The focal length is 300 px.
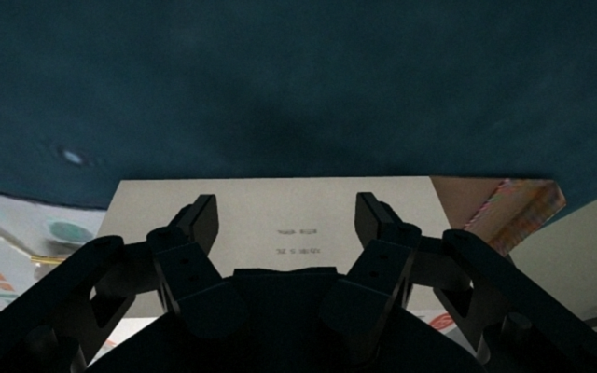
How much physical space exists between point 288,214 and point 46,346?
0.121 m

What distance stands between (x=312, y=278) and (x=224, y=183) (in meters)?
0.120

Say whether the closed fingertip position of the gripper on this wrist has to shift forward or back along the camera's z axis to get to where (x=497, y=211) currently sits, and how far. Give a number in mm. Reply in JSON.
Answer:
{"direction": "forward", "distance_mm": 66}

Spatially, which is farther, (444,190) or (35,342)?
(444,190)

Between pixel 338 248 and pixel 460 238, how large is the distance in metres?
0.070

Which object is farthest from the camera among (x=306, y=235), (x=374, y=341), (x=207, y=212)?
(x=306, y=235)

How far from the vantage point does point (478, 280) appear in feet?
0.284

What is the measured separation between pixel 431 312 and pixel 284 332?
0.352 ft

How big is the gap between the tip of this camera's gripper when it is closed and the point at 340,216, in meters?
0.036

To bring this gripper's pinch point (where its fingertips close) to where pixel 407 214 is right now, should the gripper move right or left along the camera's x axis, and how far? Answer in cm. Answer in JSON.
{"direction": "right", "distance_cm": 7.0}

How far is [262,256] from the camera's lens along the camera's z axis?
0.516 ft

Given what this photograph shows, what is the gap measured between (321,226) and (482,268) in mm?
92

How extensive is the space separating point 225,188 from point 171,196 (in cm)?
3.3

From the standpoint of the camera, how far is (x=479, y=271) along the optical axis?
0.086m

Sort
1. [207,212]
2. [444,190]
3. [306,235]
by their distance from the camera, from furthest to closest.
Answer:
[444,190], [306,235], [207,212]

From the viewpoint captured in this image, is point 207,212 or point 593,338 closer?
point 593,338

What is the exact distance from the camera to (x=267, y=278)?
0.085 m

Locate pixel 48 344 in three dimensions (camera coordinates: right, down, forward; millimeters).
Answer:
(-55, 35, 65)

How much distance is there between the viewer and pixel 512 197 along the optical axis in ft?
0.684

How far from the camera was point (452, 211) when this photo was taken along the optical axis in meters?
0.223

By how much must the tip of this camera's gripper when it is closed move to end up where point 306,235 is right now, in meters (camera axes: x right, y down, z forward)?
(0.011, 0.015, 0.010)

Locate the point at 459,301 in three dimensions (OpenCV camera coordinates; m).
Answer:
(0.055, 0.039, 0.102)

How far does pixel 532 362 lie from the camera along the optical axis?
0.219 feet

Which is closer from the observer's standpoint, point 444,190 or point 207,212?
point 207,212

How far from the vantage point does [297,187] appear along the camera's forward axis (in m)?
0.188

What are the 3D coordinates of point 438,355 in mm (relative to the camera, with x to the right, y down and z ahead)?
(29, 35, 61)

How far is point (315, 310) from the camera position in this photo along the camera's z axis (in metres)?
0.073
